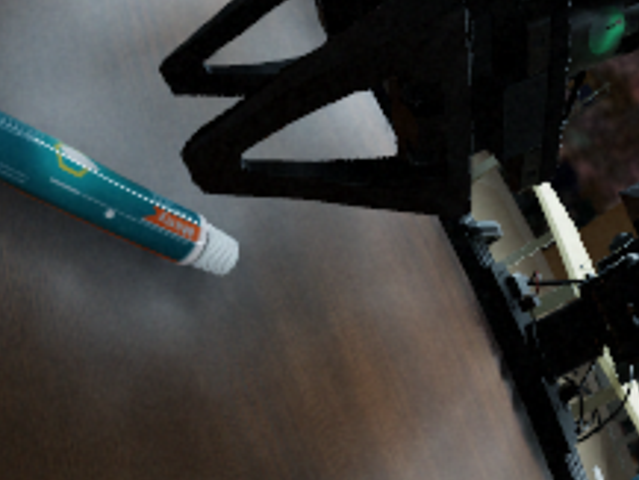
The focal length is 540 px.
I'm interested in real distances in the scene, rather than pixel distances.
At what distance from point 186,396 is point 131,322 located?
0.107 feet

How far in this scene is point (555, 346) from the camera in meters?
0.458

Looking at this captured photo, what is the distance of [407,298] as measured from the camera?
37.2 cm

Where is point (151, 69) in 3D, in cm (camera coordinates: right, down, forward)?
(-8.6, -8.8, 25.8)

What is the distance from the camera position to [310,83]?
0.404ft

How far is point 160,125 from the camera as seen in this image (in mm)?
242

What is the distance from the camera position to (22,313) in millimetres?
141

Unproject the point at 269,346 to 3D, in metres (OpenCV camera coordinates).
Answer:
(-0.021, 0.046, 0.229)

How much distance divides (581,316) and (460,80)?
401 mm

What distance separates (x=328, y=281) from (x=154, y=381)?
0.462 feet

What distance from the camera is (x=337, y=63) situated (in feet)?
0.391

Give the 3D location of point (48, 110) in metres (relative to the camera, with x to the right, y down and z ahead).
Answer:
(-0.105, -0.049, 0.186)

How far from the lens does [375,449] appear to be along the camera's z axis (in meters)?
0.255

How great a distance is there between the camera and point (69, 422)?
13.8 centimetres

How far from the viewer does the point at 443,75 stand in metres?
0.120
